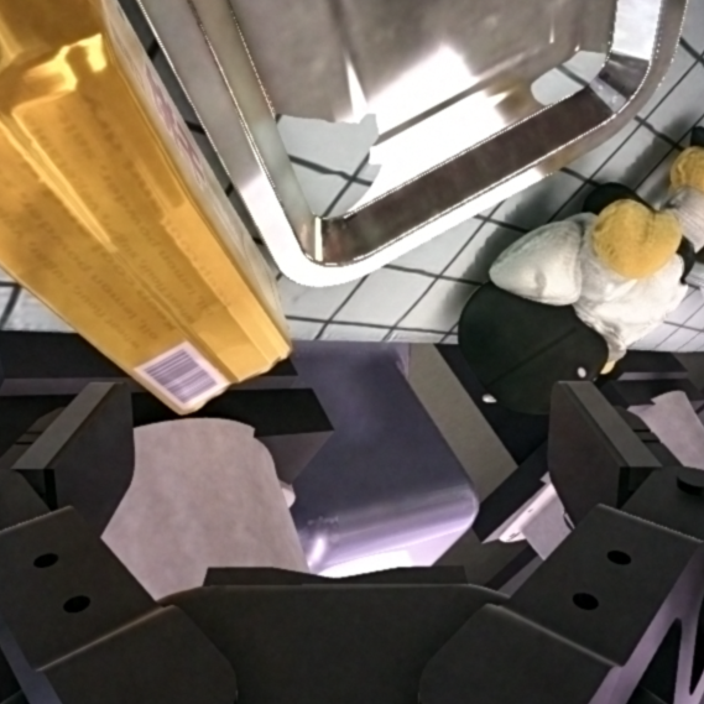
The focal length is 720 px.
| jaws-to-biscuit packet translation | 2.3 in to the left / 2.4 in up / 0.4 in forward. |
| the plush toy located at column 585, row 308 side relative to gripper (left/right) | Right. |
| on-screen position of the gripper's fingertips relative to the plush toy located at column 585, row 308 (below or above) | Below. |
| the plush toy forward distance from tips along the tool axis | 7.2 in. |
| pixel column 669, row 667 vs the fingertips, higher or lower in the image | Lower. |
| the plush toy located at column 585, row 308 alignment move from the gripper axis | 4.4 in to the right / 1.2 in down. |
